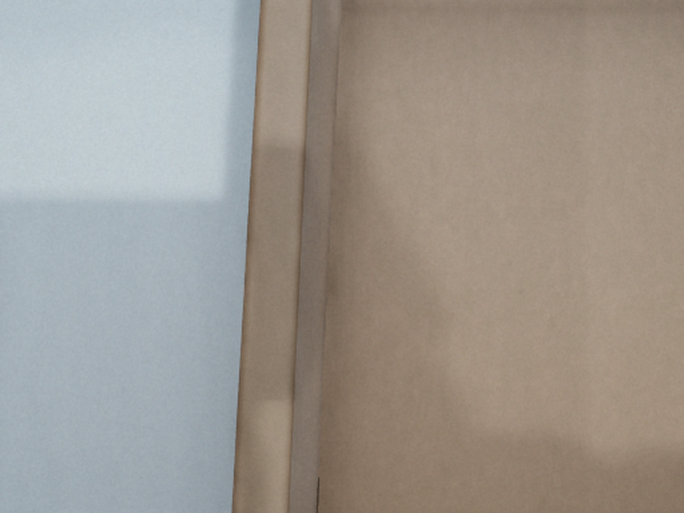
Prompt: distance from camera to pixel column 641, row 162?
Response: 147 millimeters

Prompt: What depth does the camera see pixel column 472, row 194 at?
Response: 147 millimeters

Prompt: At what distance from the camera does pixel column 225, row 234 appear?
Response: 151 millimeters

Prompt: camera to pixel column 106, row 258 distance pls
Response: 151 millimeters

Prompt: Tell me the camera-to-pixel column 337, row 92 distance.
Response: 150 millimeters

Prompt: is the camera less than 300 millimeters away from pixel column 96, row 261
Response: Yes

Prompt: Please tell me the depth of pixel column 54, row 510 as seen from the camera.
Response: 145 millimeters

